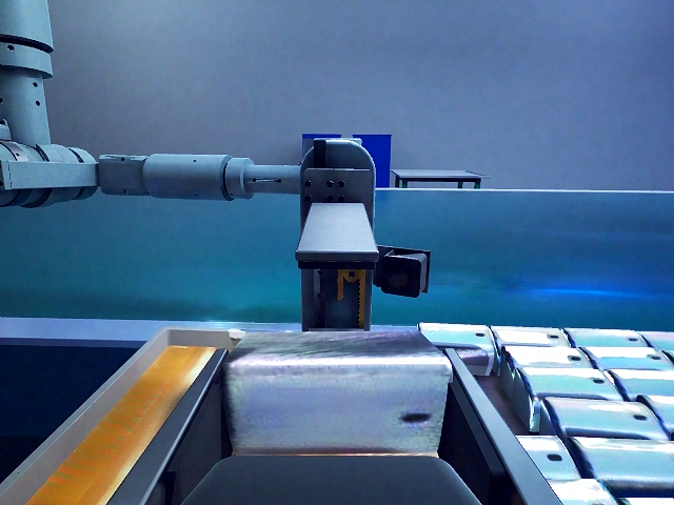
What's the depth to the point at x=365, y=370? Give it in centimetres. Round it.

11 cm, roughly.

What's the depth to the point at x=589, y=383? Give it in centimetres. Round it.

30 cm, roughly.

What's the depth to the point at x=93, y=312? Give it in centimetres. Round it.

52 cm, roughly.

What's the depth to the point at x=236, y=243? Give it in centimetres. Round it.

89 cm, roughly.

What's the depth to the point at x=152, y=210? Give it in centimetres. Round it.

131 cm, roughly.

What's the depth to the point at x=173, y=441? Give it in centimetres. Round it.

9 cm, roughly.

